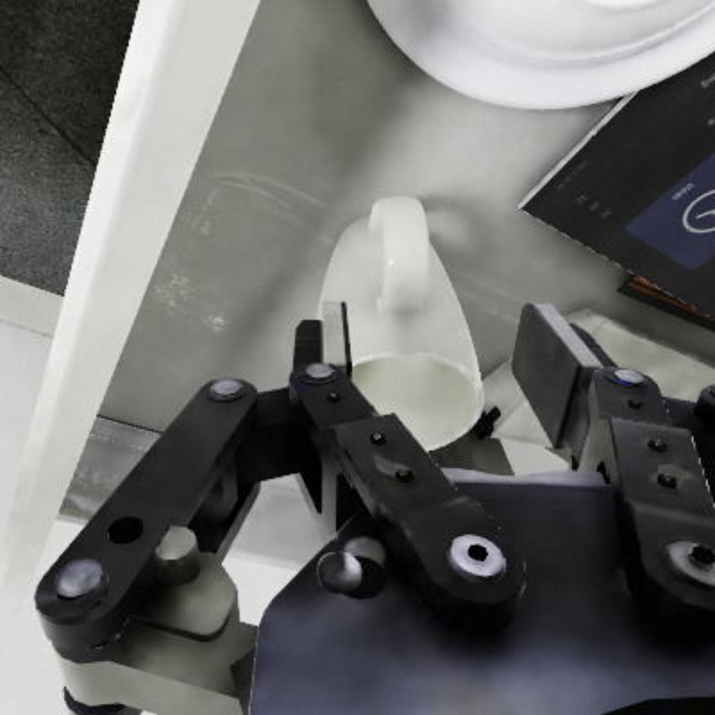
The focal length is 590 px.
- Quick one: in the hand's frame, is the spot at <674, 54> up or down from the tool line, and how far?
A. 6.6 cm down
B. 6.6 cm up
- B
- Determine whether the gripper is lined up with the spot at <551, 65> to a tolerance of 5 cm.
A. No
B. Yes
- A
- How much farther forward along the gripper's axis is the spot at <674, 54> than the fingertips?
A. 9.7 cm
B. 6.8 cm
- A
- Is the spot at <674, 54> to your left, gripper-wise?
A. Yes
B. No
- B
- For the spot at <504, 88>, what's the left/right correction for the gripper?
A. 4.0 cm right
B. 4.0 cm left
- A
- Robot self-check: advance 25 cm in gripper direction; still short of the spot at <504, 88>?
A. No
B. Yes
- A
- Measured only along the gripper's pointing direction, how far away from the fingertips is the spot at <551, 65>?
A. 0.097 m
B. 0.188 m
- A
